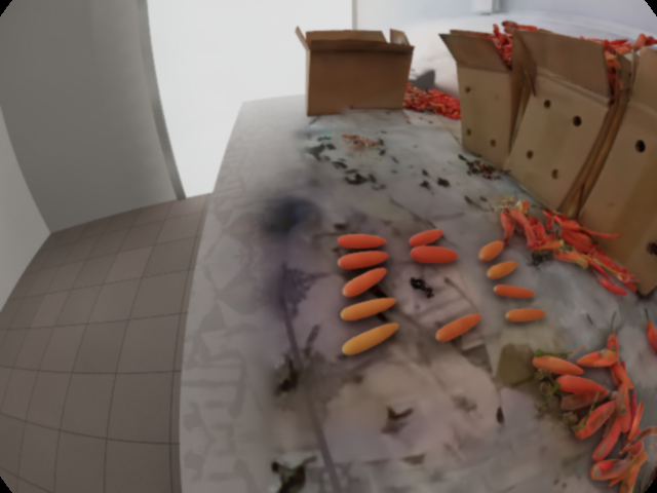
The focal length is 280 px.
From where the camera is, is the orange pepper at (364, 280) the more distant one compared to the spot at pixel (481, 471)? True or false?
True.
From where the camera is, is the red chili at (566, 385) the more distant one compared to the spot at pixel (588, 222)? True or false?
False.
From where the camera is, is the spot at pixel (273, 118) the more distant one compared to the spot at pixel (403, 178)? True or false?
True.
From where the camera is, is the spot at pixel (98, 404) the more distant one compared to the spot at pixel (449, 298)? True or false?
True.
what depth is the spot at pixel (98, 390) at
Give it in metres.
0.748 m.
